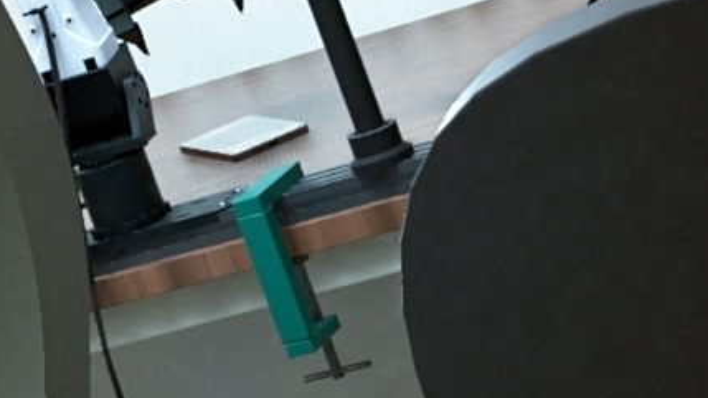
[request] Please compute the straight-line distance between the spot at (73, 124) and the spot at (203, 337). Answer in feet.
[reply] approx. 3.2 feet
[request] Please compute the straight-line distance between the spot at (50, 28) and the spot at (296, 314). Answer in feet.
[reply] approx. 1.0 feet
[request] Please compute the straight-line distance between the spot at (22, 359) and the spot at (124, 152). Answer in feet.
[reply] approx. 2.9 feet
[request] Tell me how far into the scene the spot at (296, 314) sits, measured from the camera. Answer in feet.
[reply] approx. 10.2 feet
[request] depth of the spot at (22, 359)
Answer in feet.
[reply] approx. 7.6 feet
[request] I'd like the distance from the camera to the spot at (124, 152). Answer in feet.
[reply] approx. 10.5 feet
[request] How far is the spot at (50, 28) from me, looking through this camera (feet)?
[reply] approx. 10.4 feet
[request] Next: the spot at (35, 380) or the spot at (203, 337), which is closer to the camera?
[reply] the spot at (35, 380)
